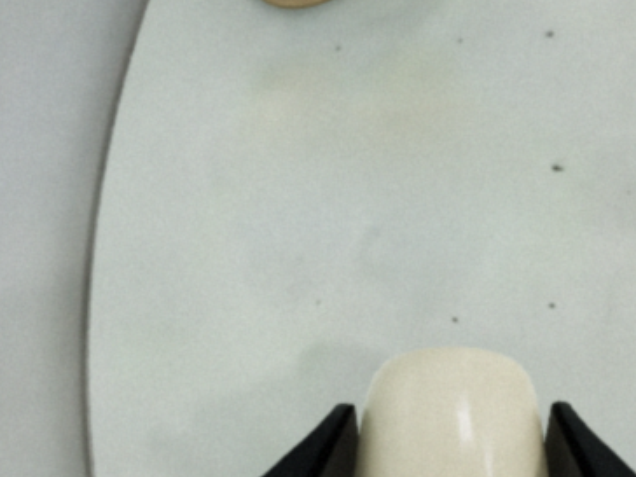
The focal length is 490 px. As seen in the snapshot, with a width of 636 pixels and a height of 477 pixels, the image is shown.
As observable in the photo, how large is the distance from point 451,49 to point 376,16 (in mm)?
59

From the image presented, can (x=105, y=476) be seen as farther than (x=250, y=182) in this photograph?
Yes

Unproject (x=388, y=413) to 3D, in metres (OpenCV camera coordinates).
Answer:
(0.017, 0.044, 0.119)

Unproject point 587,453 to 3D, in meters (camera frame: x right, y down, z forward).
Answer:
(0.060, 0.051, 0.093)

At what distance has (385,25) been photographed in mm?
305

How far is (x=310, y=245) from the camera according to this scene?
11.93 inches

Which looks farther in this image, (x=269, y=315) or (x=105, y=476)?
(x=105, y=476)

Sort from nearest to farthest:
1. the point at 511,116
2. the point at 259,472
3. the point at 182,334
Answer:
the point at 511,116
the point at 259,472
the point at 182,334

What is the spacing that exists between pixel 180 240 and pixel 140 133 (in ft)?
0.32

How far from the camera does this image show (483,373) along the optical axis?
116 millimetres

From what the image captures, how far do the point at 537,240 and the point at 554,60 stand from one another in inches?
4.52

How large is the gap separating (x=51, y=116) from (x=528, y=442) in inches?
14.19

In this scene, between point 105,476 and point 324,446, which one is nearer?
point 324,446

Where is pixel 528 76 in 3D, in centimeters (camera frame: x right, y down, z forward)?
(12.4, -10.1, 26.7)

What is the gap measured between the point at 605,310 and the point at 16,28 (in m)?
0.42

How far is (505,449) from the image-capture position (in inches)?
4.04

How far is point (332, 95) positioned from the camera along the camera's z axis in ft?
1.02

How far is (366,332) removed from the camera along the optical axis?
0.28 meters

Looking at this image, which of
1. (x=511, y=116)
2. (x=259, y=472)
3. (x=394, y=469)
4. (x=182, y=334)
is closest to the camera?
(x=394, y=469)

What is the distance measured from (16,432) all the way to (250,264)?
0.22m

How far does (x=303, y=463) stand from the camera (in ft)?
0.35

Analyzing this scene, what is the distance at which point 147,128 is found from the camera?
1.196ft

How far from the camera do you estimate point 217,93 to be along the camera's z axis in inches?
13.55
